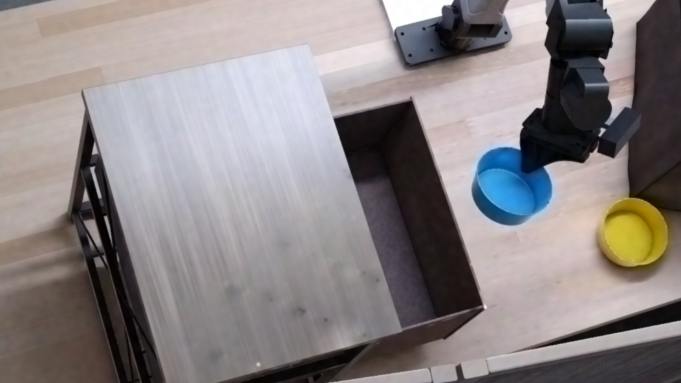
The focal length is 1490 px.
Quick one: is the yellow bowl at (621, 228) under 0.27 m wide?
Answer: yes
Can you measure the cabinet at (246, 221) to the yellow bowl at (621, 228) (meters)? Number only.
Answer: 0.87
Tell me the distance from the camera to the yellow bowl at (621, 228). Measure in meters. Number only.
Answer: 2.52
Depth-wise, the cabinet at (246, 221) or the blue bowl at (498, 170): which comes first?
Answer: cabinet
